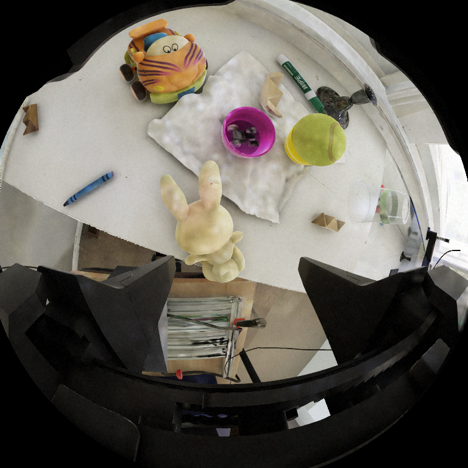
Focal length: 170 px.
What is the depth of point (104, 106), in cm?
13.0
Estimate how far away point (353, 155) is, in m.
0.256
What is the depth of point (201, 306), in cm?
44.0
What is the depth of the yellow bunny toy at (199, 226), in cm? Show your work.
True size ≈ 5.8 cm
Edge pixels: (175, 235), (230, 216)
Size in pixels = √((230 − 175)² + (235 − 216)²) = 58 px
Distance = focal length × true size ÷ size in pixels = 170 × 5.8 ÷ 58 = 17.0 cm
